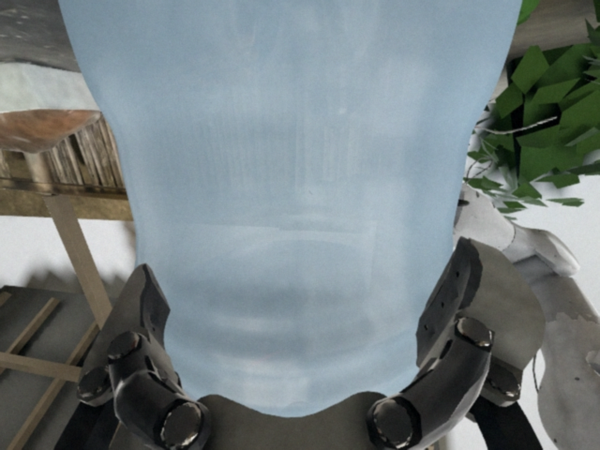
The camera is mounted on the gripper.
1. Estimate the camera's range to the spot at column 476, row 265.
The depth at the spot at column 476, row 265 is 7.5 cm.
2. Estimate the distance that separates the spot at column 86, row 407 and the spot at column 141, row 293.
The spot at column 141, row 293 lies at a distance from the spot at column 86, row 407 of about 3.5 cm.
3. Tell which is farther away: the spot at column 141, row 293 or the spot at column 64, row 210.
Seen from the camera, of the spot at column 141, row 293 and the spot at column 64, row 210 the further one is the spot at column 64, row 210.
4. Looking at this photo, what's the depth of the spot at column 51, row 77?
The estimated depth of the spot at column 51, row 77 from the camera is 81.5 cm.
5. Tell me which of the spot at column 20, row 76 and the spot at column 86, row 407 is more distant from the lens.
Looking at the spot at column 20, row 76 and the spot at column 86, row 407, the one further back is the spot at column 20, row 76.
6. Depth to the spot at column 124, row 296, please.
Seen from the camera, the spot at column 124, row 296 lies at a depth of 9.4 cm.
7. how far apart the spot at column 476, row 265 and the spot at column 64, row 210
The direct distance between the spot at column 476, row 265 and the spot at column 64, row 210 works out to 176.9 cm.
